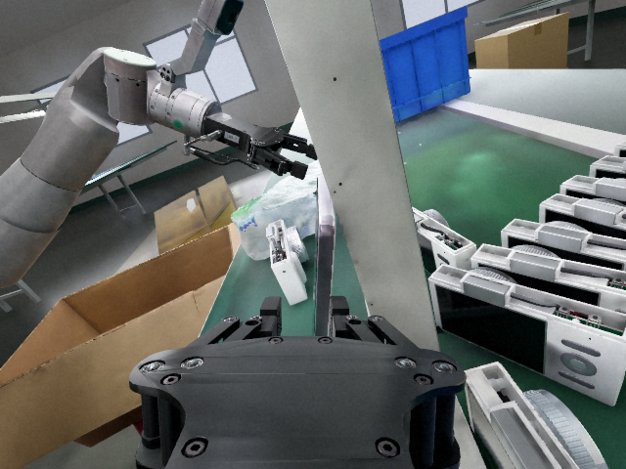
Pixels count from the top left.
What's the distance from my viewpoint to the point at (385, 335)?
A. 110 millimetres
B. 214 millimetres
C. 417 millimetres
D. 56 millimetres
A
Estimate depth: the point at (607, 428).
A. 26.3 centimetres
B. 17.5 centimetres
B
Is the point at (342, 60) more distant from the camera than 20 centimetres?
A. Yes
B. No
B
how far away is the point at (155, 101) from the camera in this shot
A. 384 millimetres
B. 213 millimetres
A
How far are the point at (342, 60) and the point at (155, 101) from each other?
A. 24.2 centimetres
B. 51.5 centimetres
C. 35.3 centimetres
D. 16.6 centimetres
C
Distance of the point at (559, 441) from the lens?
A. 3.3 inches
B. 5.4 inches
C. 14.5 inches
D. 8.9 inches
B
